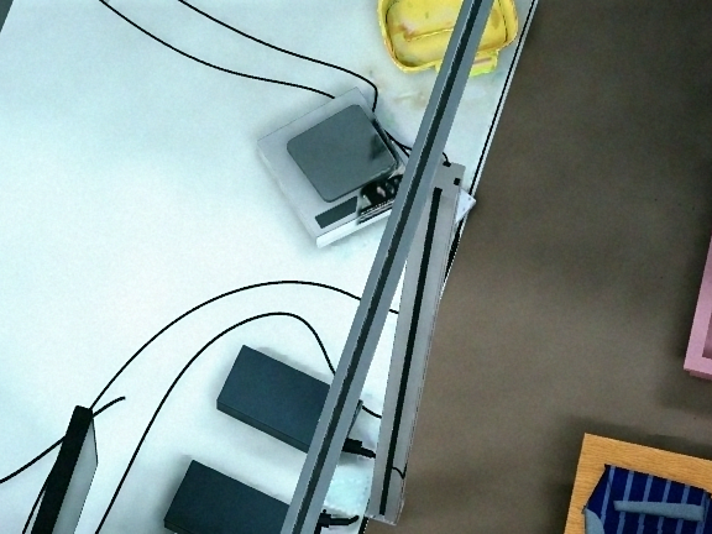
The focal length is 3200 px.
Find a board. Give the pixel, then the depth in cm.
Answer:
(663, 464), 442.2 cm

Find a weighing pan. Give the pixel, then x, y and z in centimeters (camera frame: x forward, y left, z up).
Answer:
(347, 139), at (462.5, 1.2, 18.5)

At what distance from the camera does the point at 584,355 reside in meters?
4.56

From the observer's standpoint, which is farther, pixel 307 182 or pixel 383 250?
pixel 307 182

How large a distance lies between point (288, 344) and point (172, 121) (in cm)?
38.4

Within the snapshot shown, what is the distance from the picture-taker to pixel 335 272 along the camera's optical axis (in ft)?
15.08

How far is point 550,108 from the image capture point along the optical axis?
4.70 m

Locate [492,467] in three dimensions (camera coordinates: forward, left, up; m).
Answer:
(4.497, -0.192, -0.282)

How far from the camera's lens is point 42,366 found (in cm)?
452.5

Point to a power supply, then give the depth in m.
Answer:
[260, 403], 4.477 m

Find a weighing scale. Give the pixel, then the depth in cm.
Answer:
(299, 193), 460.4 cm

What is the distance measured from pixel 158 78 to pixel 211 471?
624 millimetres

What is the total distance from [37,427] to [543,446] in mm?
712

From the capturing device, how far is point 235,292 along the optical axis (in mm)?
4575

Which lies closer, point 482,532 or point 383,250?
point 383,250

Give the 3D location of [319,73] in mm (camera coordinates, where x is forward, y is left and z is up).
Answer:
(4709, 54, 285)

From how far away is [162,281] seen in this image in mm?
4580

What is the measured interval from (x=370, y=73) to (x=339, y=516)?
26.82 inches

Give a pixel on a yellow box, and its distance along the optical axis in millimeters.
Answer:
[485,61], 4689 millimeters

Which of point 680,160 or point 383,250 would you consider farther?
point 680,160

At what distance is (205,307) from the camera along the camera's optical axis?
4568 millimetres

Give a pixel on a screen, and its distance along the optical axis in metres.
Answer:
(61, 495), 4.136 metres

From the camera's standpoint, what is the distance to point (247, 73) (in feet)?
15.43
